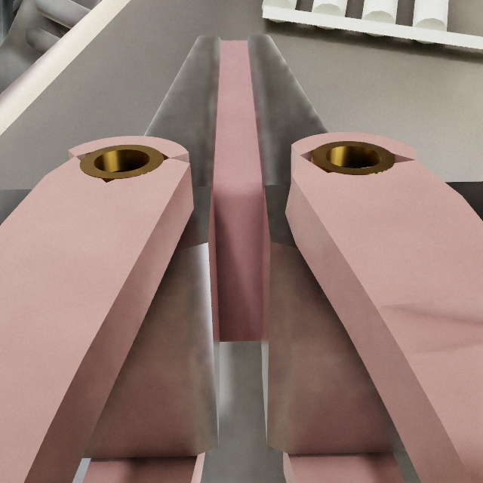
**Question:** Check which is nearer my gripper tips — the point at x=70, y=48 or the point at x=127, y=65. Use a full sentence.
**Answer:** When the point at x=70, y=48 and the point at x=127, y=65 are compared by distance to the fingertips, the closer is the point at x=127, y=65.

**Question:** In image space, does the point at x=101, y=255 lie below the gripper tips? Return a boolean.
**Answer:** True.

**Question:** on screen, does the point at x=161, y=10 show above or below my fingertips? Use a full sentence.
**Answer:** In the picture, the point at x=161, y=10 is above the fingertips.

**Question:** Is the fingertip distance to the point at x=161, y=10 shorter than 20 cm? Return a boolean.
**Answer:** true

